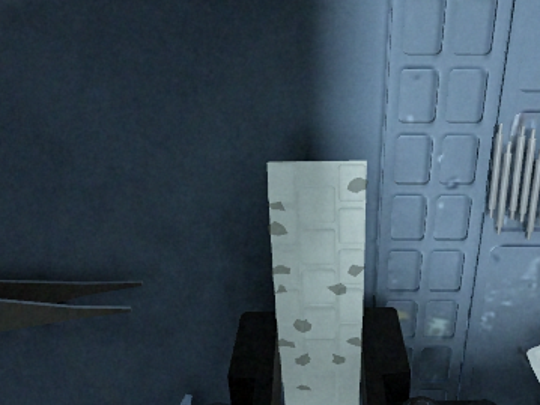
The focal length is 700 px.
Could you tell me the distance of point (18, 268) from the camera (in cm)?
15.2

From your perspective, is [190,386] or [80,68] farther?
[190,386]

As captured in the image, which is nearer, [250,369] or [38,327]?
[250,369]

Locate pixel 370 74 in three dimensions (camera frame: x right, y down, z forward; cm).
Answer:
(1.8, -2.3, 12.7)

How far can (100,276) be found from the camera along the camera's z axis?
152mm

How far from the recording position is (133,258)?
14.9 centimetres

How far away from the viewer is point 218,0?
0.12 m

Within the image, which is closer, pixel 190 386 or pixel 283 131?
pixel 283 131

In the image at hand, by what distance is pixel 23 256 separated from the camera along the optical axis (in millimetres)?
151

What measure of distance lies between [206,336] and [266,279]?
0.069 feet

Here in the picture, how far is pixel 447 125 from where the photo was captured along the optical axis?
0.429ft

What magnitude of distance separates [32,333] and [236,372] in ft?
0.20

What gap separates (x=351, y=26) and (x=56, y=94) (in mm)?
56

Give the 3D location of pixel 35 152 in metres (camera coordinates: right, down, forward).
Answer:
(-0.045, -0.009, 0.139)

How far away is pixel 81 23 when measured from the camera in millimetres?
127

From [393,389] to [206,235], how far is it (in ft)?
0.16

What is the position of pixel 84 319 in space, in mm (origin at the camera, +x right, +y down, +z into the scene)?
(-41, 26, 158)

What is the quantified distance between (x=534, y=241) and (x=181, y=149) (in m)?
0.07

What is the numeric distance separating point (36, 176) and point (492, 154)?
0.294 ft

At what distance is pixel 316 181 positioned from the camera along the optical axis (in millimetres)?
123

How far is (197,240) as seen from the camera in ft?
0.48
